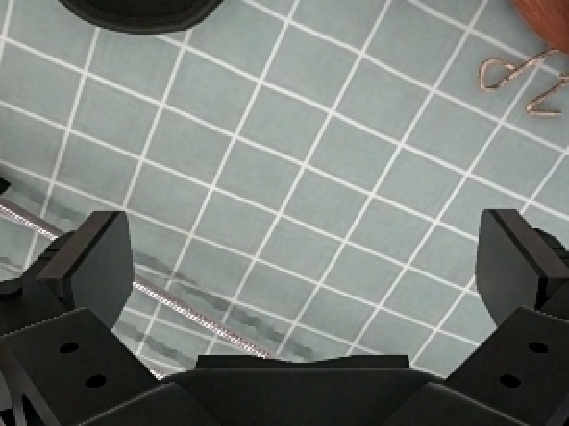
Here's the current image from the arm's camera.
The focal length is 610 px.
Prompt: Estimate the true distance between the spot at x=493, y=125 and the spot at x=272, y=144. Use inches. Answer in a sentence.
Response: The vector from the spot at x=493, y=125 to the spot at x=272, y=144 has a length of 5.3 in.

Prompt: I need to know: is the spot at x=229, y=137 nearer the camera than the spot at x=491, y=361 is? Return a boolean.
Response: False

Prompt: How much distance separates the camera from the spot at x=158, y=83? Use inches. Answer in a sentence.
Response: The spot at x=158, y=83 appears at a camera distance of 13.9 in.

Prompt: Which of these is closer to the viewer: the spot at x=333, y=350 or the spot at x=493, y=125? Answer in a sentence.
Response: Looking at the spot at x=333, y=350 and the spot at x=493, y=125, what sits nearer the lens is the spot at x=493, y=125.

Prompt: how about the spot at x=470, y=269, is it farther than 30 in from the camera
Return a boolean.
Response: False

Prompt: Work out how far the spot at x=272, y=144 is from the camera's viewpoint. Use inches. Answer in a sentence.
Response: The scene depth at the spot at x=272, y=144 is 14.6 in.

Prompt: distance the spot at x=333, y=350 and the spot at x=229, y=137
Use inches. Answer in a sentence.
Response: The actual distance between the spot at x=333, y=350 and the spot at x=229, y=137 is close to 7.2 in.

